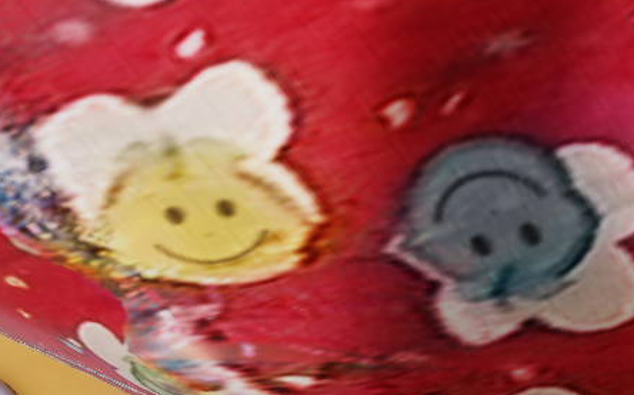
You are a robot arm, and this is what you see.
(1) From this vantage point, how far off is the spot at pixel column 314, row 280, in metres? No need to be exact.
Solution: 0.18 m
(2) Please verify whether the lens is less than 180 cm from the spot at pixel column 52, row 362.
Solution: yes
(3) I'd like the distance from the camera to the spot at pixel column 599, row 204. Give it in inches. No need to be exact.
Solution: 7 in
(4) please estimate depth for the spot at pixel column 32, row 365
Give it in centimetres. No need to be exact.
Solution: 76 cm
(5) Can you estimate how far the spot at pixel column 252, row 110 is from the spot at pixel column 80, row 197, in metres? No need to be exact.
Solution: 0.04 m
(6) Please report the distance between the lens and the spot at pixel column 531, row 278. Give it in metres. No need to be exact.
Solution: 0.17 m
